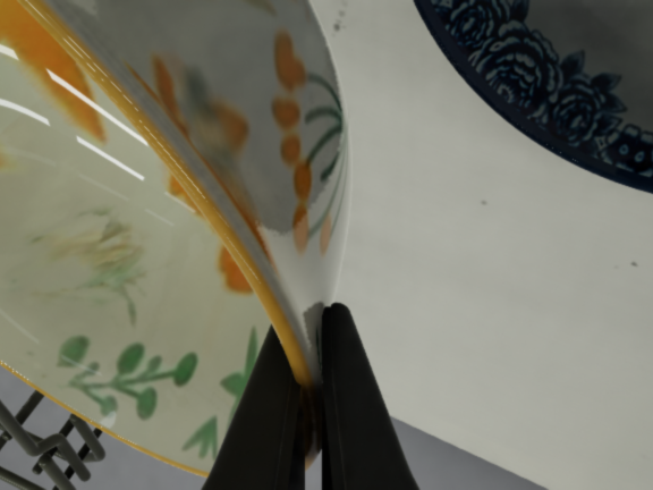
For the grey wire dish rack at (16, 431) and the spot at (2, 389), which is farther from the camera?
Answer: the spot at (2, 389)
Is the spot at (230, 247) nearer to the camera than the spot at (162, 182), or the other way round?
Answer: the spot at (230, 247)
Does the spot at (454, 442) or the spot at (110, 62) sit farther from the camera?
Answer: the spot at (454, 442)
